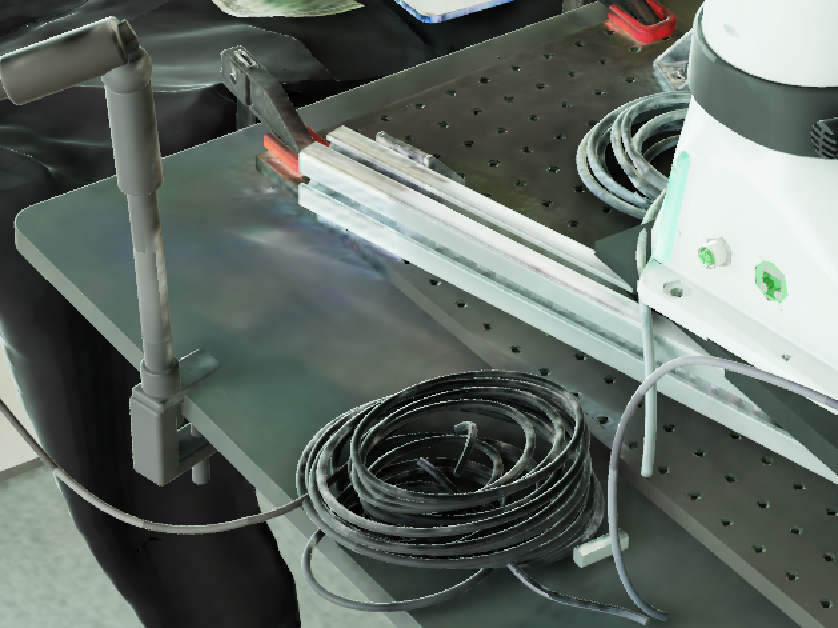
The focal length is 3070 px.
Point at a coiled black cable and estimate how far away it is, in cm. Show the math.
Pixel: (351, 530)
Opposite edges: (313, 534), (590, 435)
Size in the image = sqrt((590 - 313)**2 + (534 - 435)**2) = 294 px
Real size ~ 15.3 cm
Depth = focal length * real size / size in the image = 3070 * 15.3 / 294 = 159.8 cm
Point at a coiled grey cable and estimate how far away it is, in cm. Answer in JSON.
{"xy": [674, 107], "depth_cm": 188.3}
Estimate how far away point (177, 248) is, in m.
1.791
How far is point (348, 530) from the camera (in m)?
1.553
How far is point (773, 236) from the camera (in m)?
1.597
